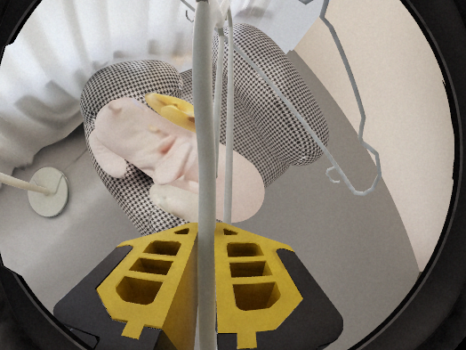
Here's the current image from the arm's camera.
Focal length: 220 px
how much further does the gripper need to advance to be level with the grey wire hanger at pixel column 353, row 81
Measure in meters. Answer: 0.124 m
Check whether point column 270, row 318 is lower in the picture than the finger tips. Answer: yes
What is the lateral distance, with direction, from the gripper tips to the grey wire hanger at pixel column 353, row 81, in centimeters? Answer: right by 14.0 cm
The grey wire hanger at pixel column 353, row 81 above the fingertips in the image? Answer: yes
